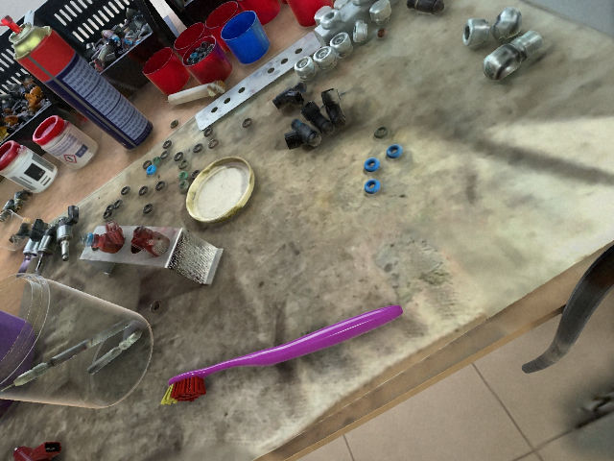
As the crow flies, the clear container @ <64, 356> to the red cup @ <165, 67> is 417 mm.
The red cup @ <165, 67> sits 521 mm from the camera.
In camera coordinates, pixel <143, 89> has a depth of 608 mm.
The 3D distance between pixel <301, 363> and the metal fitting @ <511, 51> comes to 296 mm.
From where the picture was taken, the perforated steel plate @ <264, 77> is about 464 mm away.
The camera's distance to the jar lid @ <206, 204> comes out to 393 mm.
